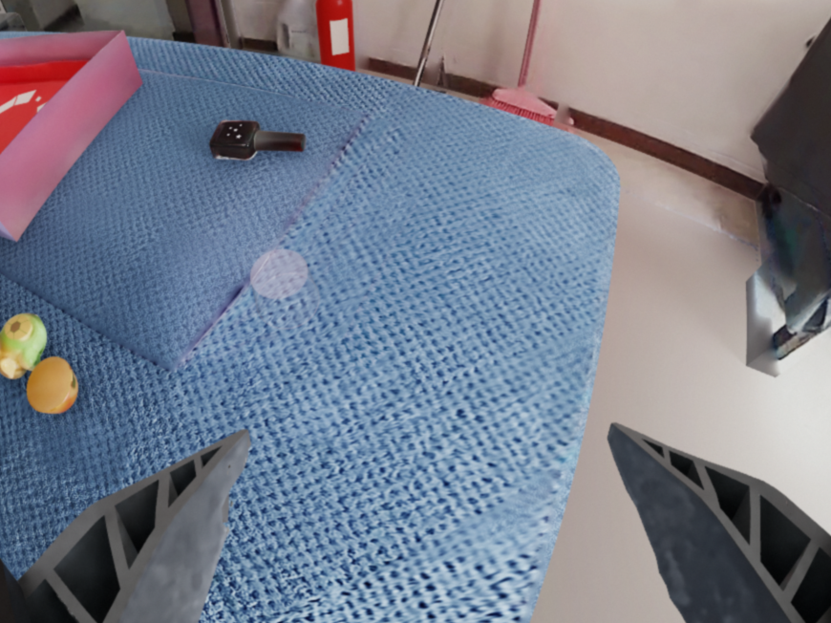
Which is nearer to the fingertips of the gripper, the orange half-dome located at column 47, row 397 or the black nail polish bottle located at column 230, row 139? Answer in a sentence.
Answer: In the comparison of the orange half-dome located at column 47, row 397 and the black nail polish bottle located at column 230, row 139, the gripper's nearest is the orange half-dome.
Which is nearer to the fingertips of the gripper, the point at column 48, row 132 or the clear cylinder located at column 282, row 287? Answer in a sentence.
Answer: In the comparison of the point at column 48, row 132 and the clear cylinder located at column 282, row 287, the gripper's nearest is the clear cylinder located at column 282, row 287.
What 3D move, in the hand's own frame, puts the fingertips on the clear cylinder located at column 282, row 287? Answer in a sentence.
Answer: Move the gripper 7.7 cm to the left, 3.6 cm down and 18.6 cm forward.
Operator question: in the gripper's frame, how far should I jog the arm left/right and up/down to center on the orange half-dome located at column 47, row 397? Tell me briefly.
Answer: Go 23.6 cm to the left and 9.1 cm down.
